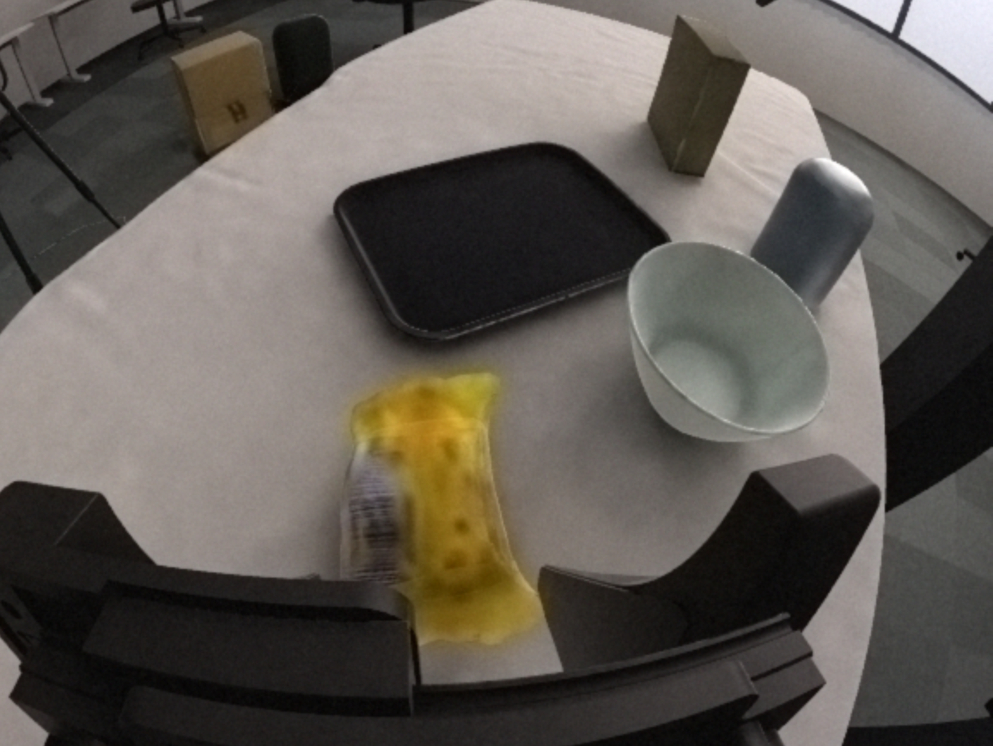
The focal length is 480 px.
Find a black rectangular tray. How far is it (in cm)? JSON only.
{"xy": [445, 227], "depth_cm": 31.2}
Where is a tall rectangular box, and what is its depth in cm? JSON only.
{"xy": [703, 117], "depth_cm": 31.9}
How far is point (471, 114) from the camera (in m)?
0.420
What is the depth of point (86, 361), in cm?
25.0
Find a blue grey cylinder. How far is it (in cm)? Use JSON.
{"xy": [803, 250], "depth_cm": 25.1}
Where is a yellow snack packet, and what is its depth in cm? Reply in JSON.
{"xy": [423, 471], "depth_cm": 18.0}
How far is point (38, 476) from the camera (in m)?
0.202
